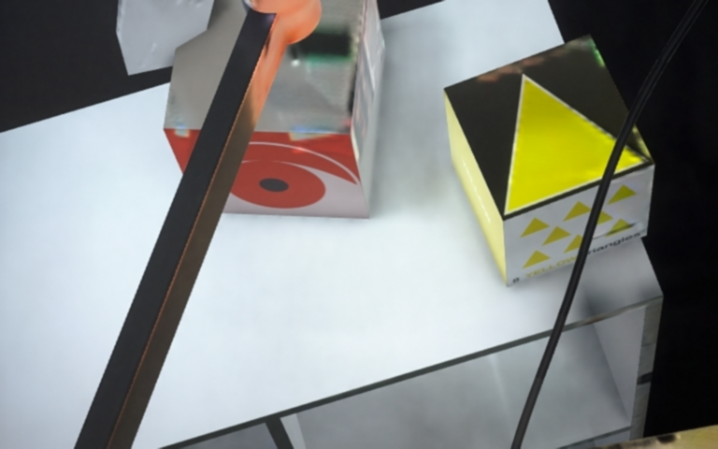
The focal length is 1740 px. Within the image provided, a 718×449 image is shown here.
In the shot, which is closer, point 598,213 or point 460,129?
point 598,213

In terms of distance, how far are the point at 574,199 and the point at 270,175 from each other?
22.9cm

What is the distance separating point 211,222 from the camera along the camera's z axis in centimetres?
75.7

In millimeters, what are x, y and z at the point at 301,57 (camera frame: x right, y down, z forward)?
(-41, -119, 1246)

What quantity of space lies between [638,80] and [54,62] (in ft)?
2.34

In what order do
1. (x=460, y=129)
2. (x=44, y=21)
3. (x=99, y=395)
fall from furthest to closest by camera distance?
(x=44, y=21) > (x=460, y=129) > (x=99, y=395)

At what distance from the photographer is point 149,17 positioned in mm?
1240

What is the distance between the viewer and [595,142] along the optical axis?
1.22 metres

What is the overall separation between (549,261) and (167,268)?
603mm

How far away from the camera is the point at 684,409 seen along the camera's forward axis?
74.16 inches

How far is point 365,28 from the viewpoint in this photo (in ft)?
4.18

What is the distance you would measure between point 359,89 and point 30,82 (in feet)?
3.20

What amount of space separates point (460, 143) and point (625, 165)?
0.418 feet

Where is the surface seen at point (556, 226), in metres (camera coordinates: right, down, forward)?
(0.141, 0.002, 1.240)

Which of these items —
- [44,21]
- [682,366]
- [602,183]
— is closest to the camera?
[602,183]

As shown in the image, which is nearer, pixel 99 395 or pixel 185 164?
pixel 99 395

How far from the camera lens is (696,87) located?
204.5 centimetres

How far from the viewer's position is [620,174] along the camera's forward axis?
1.21 m

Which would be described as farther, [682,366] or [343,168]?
[682,366]

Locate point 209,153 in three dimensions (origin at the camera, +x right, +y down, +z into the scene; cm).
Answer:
(-6.4, -3.0, 75.1)

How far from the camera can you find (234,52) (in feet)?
2.53

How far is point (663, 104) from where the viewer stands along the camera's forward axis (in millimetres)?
2040

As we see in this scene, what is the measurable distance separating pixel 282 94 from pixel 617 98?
23.7cm
